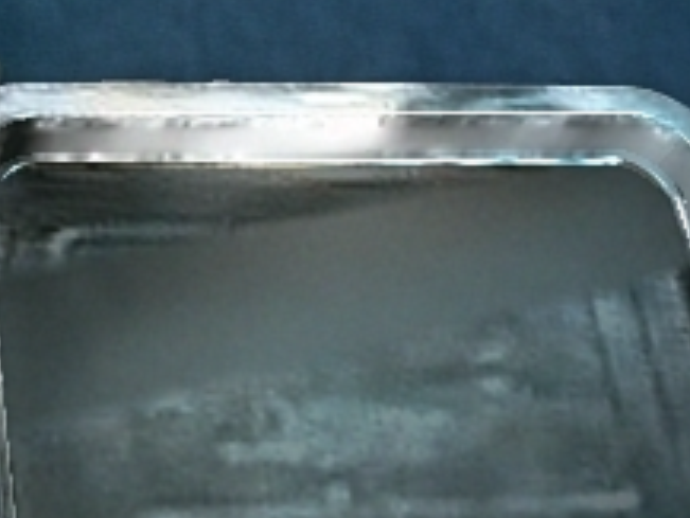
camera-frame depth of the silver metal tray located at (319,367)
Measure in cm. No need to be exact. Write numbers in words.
forty-nine centimetres
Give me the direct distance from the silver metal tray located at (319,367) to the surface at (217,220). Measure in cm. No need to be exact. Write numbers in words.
five centimetres
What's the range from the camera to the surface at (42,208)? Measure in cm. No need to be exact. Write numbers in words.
forty-nine centimetres
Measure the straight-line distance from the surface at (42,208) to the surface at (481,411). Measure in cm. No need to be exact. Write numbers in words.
fourteen centimetres
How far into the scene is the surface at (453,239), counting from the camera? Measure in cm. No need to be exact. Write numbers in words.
fifty-two centimetres
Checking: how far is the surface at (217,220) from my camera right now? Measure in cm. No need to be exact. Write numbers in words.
fifty centimetres
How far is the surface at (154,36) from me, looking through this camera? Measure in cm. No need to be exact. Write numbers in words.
fifty-three centimetres
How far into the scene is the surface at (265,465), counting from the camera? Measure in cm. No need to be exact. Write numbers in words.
forty-seven centimetres
